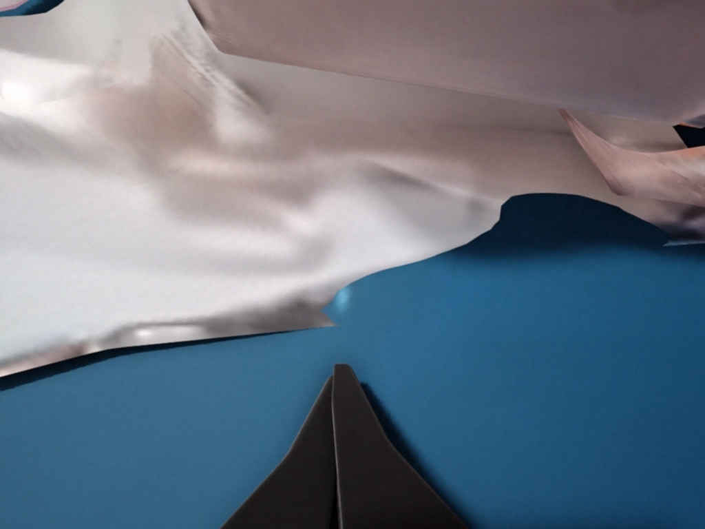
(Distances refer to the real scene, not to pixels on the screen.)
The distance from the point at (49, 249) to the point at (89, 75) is 4.1 centimeters.
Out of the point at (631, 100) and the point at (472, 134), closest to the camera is the point at (631, 100).
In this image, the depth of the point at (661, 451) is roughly 11.8 centimeters.
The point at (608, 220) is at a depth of 13.6 centimeters.
